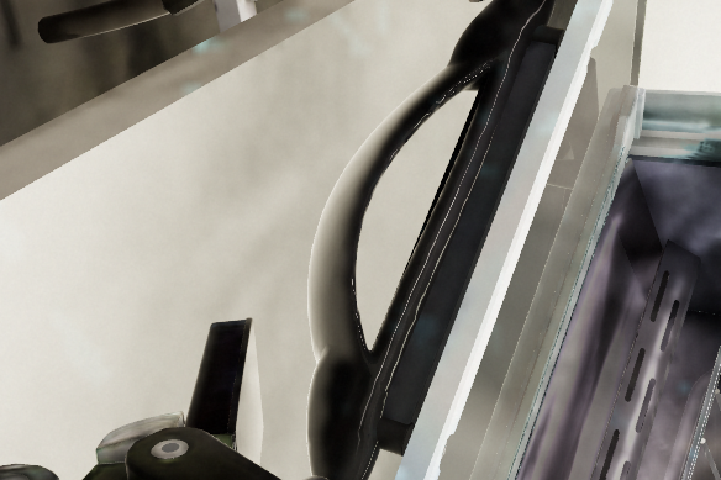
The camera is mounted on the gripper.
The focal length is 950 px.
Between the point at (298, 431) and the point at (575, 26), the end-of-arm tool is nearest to the point at (575, 26).
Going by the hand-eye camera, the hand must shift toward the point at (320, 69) up.
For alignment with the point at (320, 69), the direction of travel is left.
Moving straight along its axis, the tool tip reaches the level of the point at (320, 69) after 11.2 centimetres.
